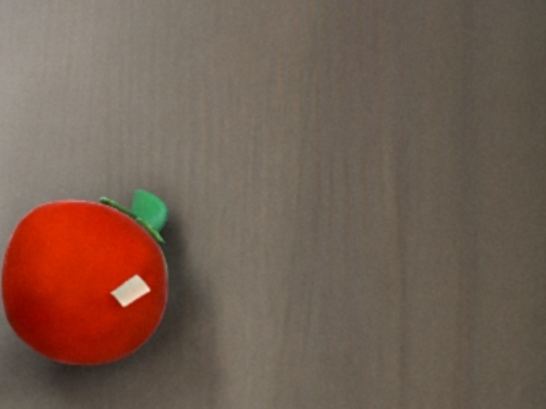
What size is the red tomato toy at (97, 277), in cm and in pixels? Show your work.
Actual size ≈ 5.0 cm
Endpoints: (1, 277), (166, 277)
Size in pixels = 166 − 1 = 165 px
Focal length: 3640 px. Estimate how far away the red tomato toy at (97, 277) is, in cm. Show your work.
Distance from the camera = focal length × actual size ÷ size in pixels = 3640 × 5.0 ÷ 165 = 110.3 cm
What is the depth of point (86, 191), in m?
1.164
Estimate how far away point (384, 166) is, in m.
1.142
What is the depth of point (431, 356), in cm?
111.2
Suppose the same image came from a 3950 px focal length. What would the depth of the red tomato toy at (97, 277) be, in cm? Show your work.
Distance from the camera = focal length × actual size ÷ size in pixels = 3950 × 5.0 ÷ 165 = 119.7 cm
